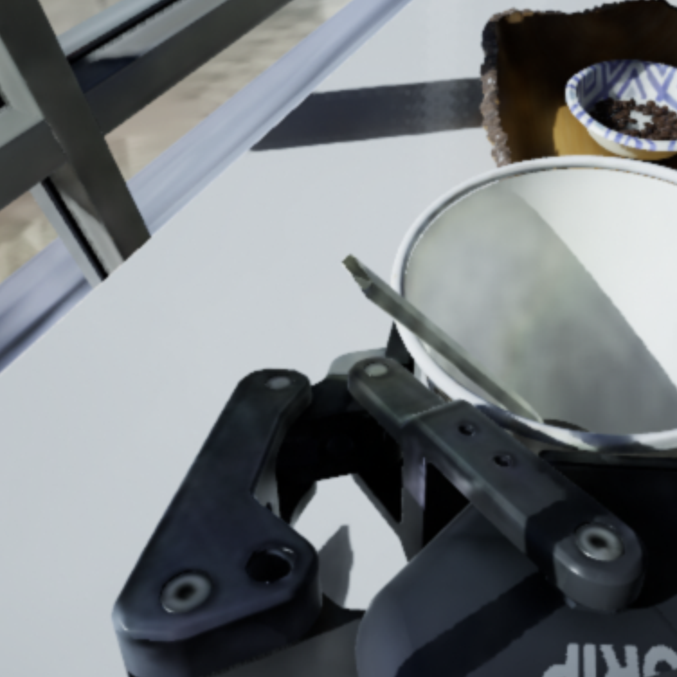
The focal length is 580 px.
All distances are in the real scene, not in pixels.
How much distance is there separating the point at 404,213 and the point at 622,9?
337 millimetres

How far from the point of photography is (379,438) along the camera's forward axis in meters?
0.118

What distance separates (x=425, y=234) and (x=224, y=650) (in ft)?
0.326

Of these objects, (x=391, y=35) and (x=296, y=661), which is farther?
(x=391, y=35)

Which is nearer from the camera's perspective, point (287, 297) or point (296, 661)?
point (296, 661)

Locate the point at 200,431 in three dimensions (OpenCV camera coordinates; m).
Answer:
(-0.089, 0.061, 0.411)

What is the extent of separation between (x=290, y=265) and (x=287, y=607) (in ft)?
1.422

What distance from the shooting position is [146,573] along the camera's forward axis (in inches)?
3.02

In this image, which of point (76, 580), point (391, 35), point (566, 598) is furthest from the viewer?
point (391, 35)

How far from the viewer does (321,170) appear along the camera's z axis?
1.854 feet

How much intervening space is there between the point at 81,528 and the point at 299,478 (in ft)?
1.018

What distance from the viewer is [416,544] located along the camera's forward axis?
104mm

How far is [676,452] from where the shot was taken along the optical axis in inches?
3.94

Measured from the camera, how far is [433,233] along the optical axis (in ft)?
0.473

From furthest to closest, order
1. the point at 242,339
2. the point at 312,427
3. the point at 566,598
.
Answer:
the point at 242,339
the point at 312,427
the point at 566,598

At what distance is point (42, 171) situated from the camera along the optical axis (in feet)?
1.848

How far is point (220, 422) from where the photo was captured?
10.5 centimetres

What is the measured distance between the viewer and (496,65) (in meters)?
0.540

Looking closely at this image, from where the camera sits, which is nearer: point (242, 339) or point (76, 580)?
point (76, 580)

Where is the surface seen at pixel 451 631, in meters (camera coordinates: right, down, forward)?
(0.014, 0.034, 0.068)

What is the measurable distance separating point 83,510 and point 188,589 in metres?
0.348

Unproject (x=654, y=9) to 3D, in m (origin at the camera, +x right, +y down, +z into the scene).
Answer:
(0.334, -0.349, 0.568)

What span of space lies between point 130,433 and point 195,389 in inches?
1.92
